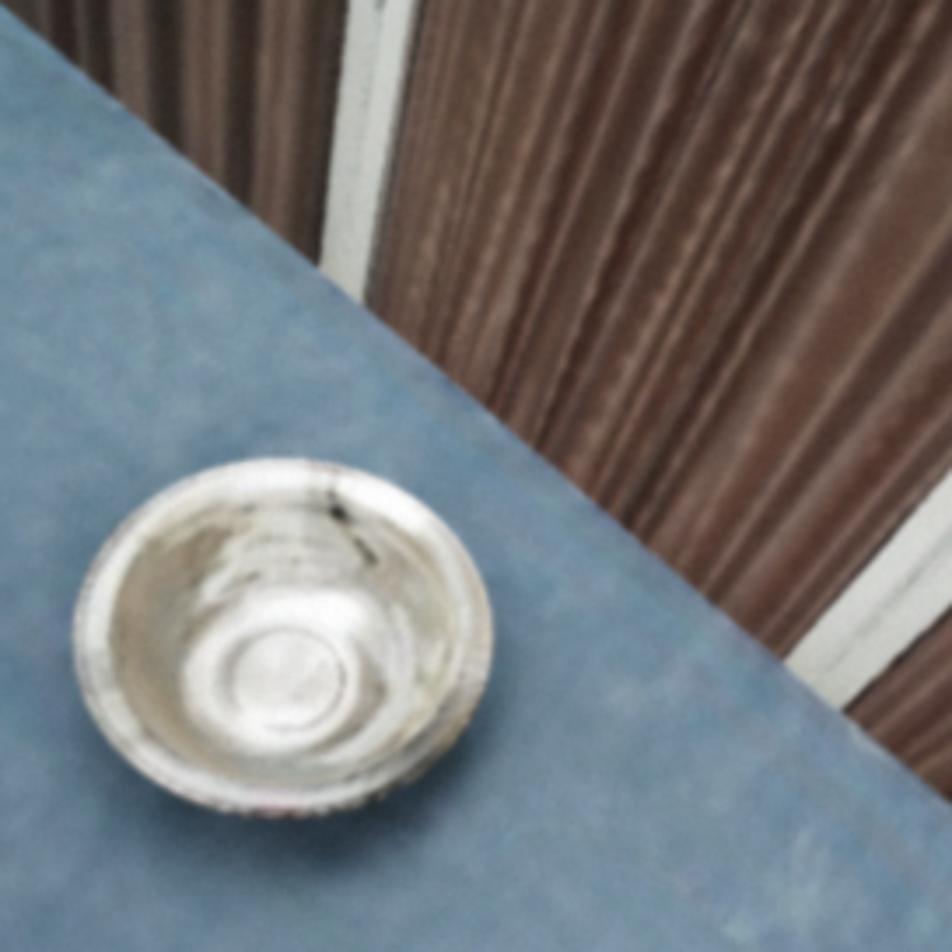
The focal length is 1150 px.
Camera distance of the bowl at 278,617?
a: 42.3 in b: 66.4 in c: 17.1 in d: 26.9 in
c
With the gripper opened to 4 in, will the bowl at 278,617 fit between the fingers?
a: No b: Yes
a
